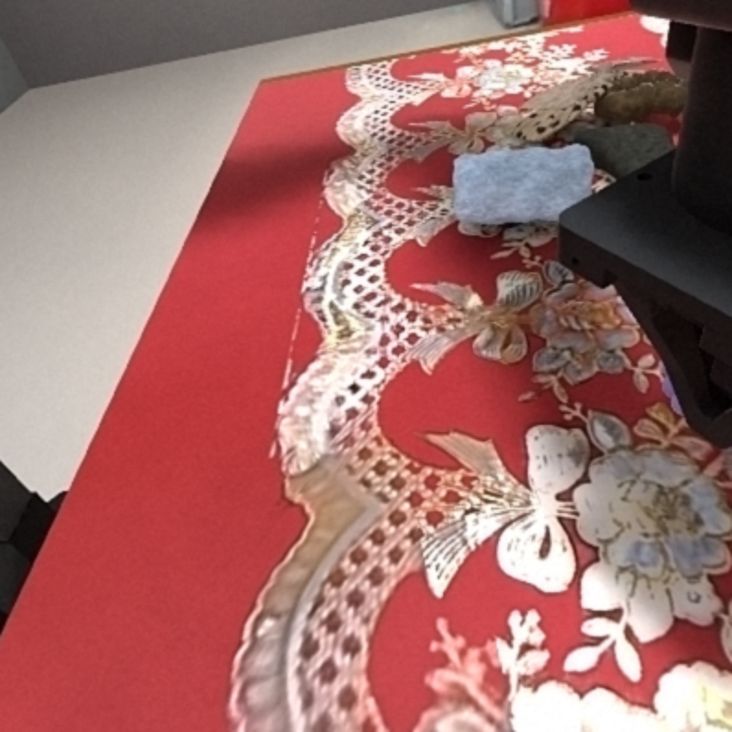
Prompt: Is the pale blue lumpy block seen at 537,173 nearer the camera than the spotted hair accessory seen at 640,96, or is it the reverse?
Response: pale blue lumpy block

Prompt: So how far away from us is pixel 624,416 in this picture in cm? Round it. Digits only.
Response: 27

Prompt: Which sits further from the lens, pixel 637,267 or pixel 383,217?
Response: pixel 383,217

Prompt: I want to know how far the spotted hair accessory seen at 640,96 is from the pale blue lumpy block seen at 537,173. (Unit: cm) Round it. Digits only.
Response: 14

